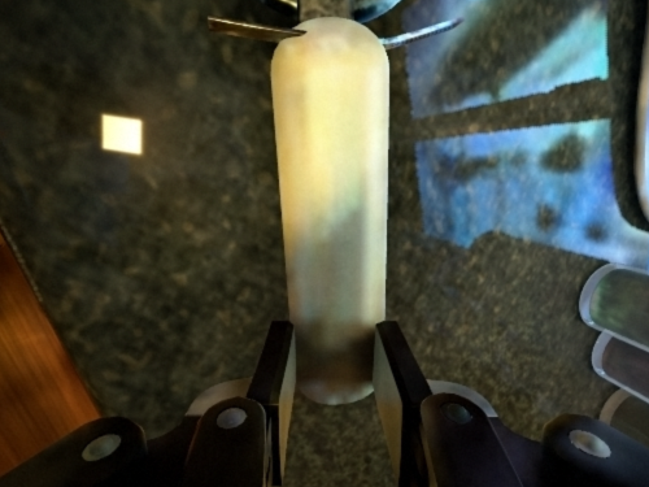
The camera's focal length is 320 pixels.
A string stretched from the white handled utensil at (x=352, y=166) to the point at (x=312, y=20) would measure 3.5 cm.
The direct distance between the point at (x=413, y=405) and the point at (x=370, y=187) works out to 5.1 cm.
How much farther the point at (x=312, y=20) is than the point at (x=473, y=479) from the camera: 3.0 cm.
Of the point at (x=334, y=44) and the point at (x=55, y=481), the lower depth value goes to the point at (x=55, y=481).
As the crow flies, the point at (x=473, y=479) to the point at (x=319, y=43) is 8.6 cm.
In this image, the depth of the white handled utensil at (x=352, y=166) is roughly 8.2 cm.
